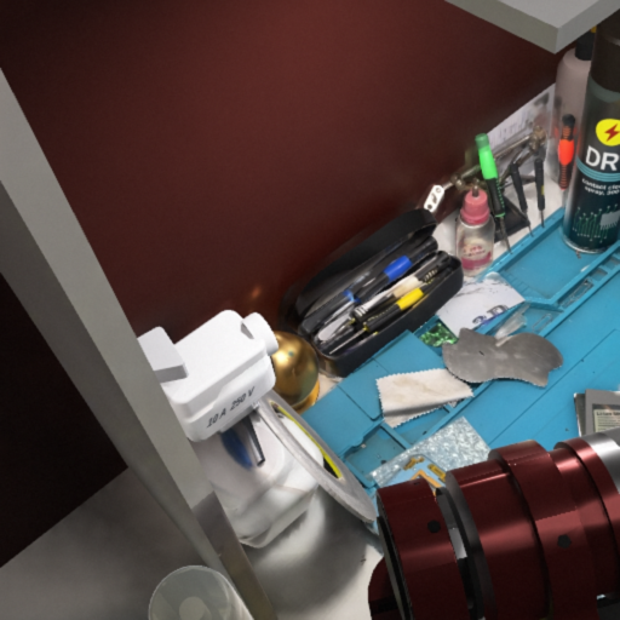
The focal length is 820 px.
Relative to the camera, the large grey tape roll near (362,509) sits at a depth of 0.562 meters.
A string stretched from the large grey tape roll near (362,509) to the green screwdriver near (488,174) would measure 0.329 meters.
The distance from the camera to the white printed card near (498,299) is 0.723 meters.
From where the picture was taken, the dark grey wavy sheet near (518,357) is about 0.689 meters away.
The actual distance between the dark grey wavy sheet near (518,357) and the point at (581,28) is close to 0.389 meters.
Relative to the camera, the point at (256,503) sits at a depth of 0.582 meters.
